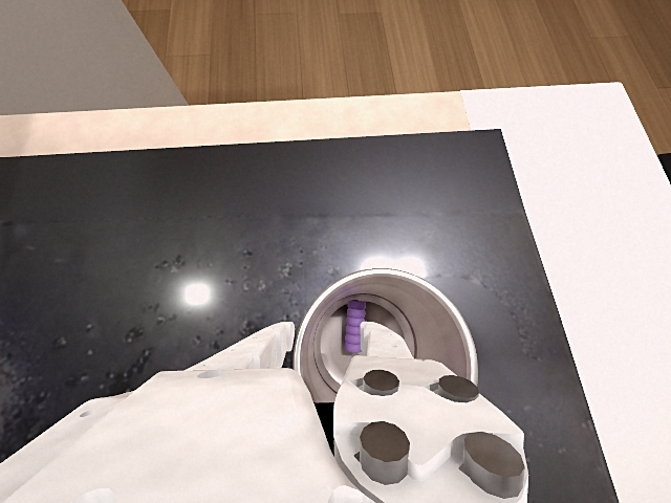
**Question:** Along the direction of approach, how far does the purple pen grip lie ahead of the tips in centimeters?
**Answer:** 7.5 cm or so.

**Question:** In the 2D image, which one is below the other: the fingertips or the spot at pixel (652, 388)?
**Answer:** In the 2D image, the spot at pixel (652, 388) is below the fingertips.

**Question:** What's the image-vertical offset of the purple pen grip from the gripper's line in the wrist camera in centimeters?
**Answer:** Target offset 3.3 cm down.

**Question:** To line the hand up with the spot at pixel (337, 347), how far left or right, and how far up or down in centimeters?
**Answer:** I'd say 0.5 cm right and 5.3 cm down.

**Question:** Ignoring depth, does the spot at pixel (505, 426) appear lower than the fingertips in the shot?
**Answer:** Yes.

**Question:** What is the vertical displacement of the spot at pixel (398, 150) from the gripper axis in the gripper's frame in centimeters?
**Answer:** 12.0 cm up in the wrist view.

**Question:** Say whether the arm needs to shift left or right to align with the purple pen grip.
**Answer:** Right, I think.

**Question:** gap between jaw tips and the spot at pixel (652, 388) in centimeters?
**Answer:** 29.6 cm, roughly.

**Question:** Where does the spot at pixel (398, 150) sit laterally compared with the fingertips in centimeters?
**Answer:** Looks like 7.0 cm right.

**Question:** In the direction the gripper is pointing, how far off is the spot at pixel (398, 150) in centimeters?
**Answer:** About 17.1 cm, forward only.

